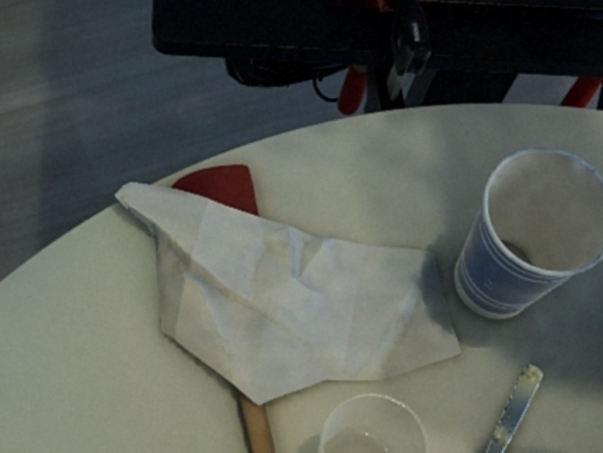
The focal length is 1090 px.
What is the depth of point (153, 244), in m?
0.790
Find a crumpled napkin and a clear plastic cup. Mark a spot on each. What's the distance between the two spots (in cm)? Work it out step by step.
Crumpled napkin: at (233, 317), depth: about 75.9 cm
Clear plastic cup: at (384, 449), depth: about 75.3 cm
Difference across the image: about 13.9 cm
Depth difference = 75.9 - 75.3 = 0.6 cm
Distance = sqrt(difference across the image^2 + depth difference^2) = sqrt(13.9^2 + 0.6^2) = 13.9 cm
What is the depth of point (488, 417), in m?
0.766
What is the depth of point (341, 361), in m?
0.760
